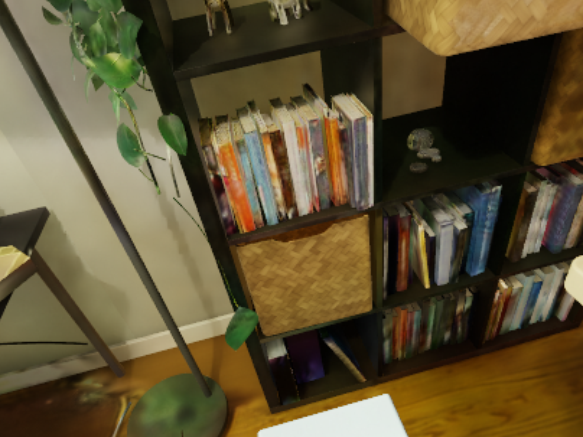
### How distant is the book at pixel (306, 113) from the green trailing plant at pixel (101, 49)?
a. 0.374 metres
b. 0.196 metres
a

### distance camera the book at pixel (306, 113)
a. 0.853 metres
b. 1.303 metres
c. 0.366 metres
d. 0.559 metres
a

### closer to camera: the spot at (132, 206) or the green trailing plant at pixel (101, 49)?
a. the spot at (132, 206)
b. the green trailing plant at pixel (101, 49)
b

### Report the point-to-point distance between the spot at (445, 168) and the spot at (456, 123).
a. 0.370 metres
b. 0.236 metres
b

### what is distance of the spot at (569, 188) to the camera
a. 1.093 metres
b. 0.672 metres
a

